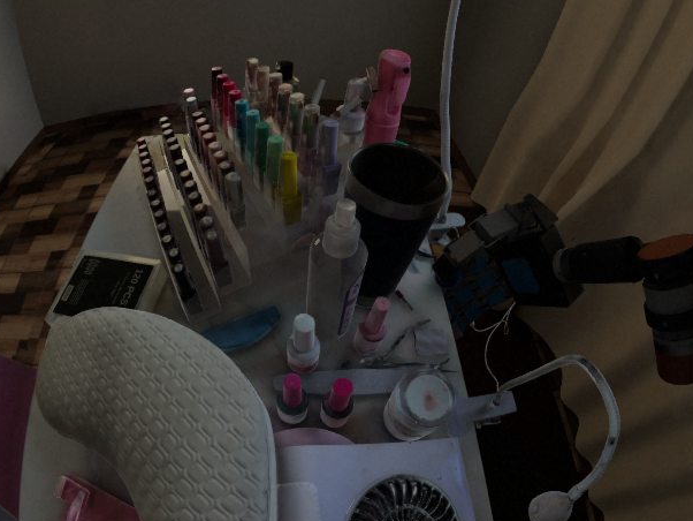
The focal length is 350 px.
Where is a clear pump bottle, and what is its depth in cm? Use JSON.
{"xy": [325, 280], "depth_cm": 28.9}
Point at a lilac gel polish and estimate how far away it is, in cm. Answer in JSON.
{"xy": [322, 168], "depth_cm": 32.0}
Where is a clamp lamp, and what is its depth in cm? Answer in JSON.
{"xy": [443, 227], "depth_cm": 49.0}
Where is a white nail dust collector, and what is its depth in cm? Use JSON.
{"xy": [340, 513], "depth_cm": 19.6}
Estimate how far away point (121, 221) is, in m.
0.41
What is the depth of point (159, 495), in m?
0.15
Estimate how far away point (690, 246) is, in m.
0.21
